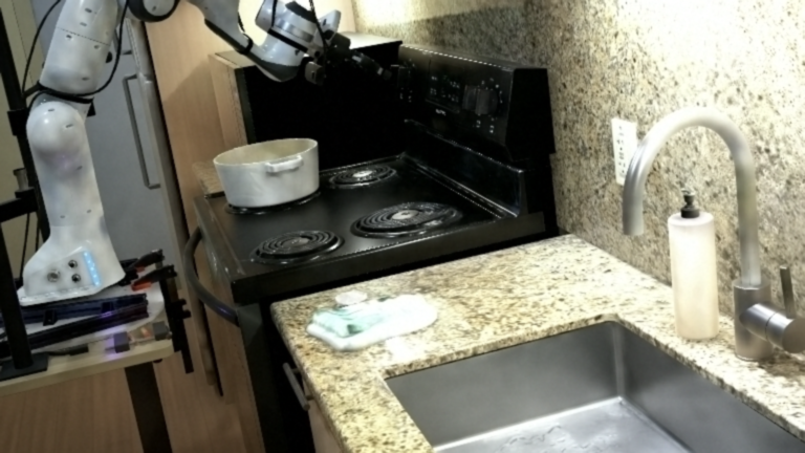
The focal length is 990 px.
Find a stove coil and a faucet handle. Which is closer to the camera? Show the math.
Stove coil: pixel (411, 212), depth ≈ 202.9 cm
Faucet handle: pixel (788, 332), depth ≈ 123.0 cm
Compare the depths: 123.0 < 202.9
Closer to the camera: faucet handle
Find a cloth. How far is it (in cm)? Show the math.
Location: (369, 331)
Endpoints: (312, 335), (435, 310)
Size in the image = √((435 − 312)² + (335 − 310)²) = 126 px
True size ≈ 20.5 cm
Distance from the camera = focal length × true size ÷ size in the image = 990 × 20.5 ÷ 126 = 161.1 cm
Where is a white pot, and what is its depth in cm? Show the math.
Location: (259, 176)
Endpoints: (221, 181), (318, 165)
Size in the image = √((318 − 221)² + (181 − 165)²) = 98 px
True size ≈ 22.7 cm
Distance from the camera = focal length × true size ÷ size in the image = 990 × 22.7 ÷ 98 = 229.3 cm
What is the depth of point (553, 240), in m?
1.928
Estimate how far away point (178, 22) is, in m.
3.121
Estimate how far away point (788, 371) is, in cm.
127.6
